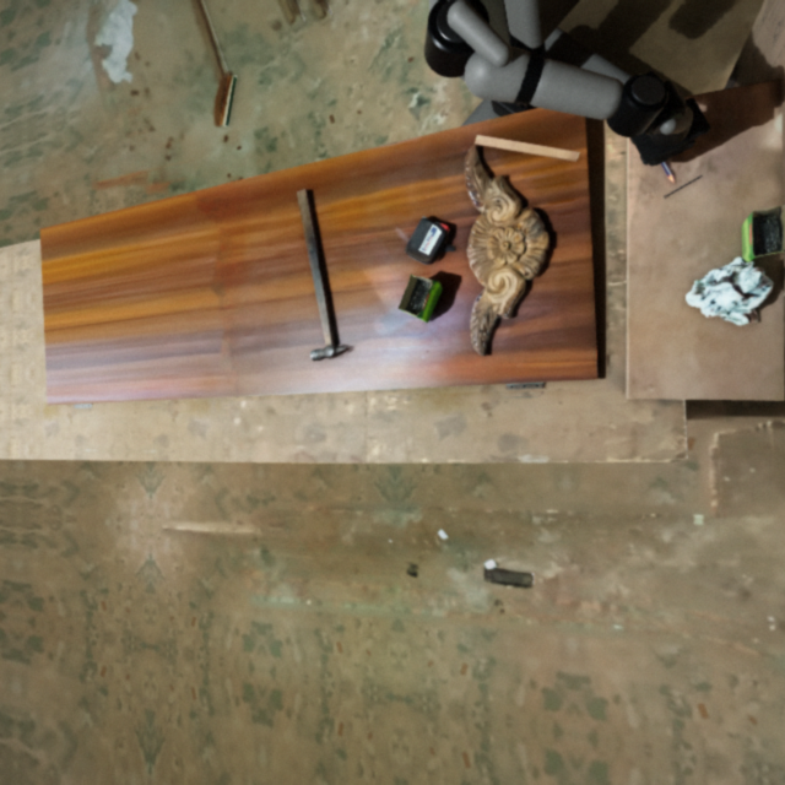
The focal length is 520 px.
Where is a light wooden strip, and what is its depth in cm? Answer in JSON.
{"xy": [528, 150], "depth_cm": 102.0}
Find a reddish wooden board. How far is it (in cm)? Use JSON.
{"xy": [134, 275], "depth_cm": 142.8}
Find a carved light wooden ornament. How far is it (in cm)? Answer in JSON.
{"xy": [514, 261], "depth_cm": 101.6}
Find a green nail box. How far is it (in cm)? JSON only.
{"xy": [748, 231], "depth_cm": 86.2}
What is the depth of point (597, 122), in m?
1.015
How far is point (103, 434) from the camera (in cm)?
150.4
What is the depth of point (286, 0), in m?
2.239
